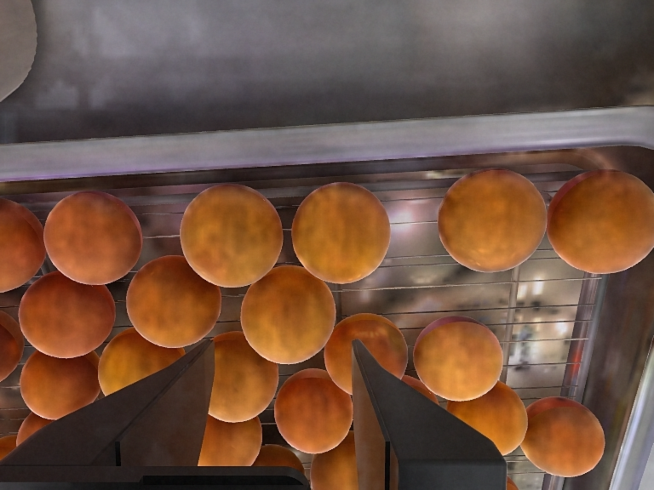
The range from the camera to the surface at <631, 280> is 21.5 cm.
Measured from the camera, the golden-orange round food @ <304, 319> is 18.8 cm away.
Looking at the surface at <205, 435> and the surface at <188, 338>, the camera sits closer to the surface at <188, 338>.
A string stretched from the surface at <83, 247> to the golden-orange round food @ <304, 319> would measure 8.4 cm.
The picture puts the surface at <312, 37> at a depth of 19.3 cm.
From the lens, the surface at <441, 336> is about 20.9 cm away.
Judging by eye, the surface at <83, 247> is 17.7 cm from the camera.
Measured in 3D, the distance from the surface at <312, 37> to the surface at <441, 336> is 13.2 cm.
